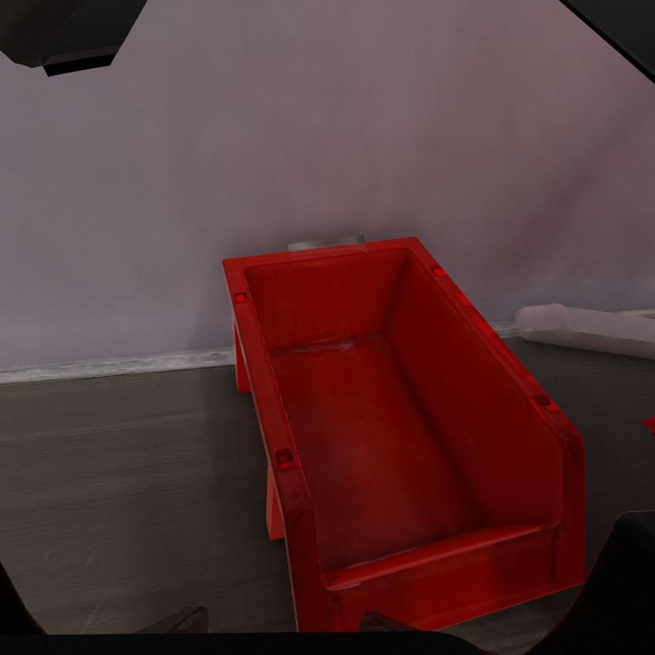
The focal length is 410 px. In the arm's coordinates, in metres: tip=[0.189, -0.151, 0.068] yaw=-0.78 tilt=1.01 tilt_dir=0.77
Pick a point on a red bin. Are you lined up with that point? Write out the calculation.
Red bin: at (354, 424)
Going straight down, the gripper lands at: (275, 635)
Error right in the image: about 0.047 m
Error up in the image: about 0.101 m
Image right, in the arm's axes = (cos(yaw), sin(yaw)) = (cos(-0.78), sin(-0.78)) = (0.711, -0.703)
Image up, in the arm's axes = (-sin(yaw), cos(yaw)) = (0.703, 0.711)
Move = error right * image right + error up * image up = 0.047 * (0.711, -0.703) + 0.101 * (0.703, 0.711) = (0.104, 0.039) m
New position = tip + move = (0.189, -0.151) + (0.104, 0.039) = (0.293, -0.112) m
Length of the move = sqrt(0.104^2 + 0.039^2) = 0.111 m
Lined up (within 0.02 m)? 0.111 >= 0.02, so no
